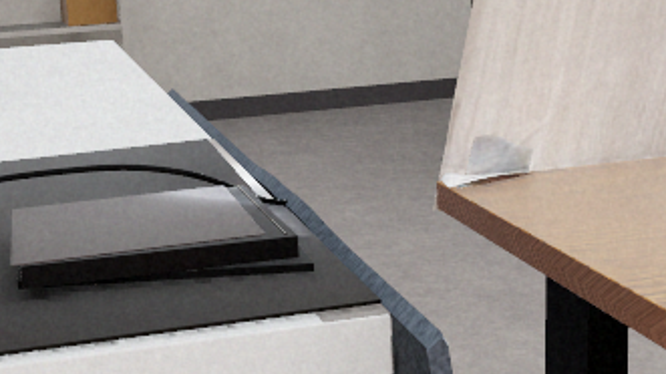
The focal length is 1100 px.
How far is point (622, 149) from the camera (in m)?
0.77
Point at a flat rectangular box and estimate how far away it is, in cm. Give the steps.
Location: (210, 236)
Opposite edges: (12, 244), (289, 227)
Apparent size = sqrt((289 - 12)^2 + (244 - 227)^2) = 278 px
Real size: about 13.5 cm
Distance = focal length * real size / apparent size = 1100 * 13.5 / 278 = 53.4 cm
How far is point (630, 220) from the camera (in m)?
0.62
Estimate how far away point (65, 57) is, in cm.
158.1
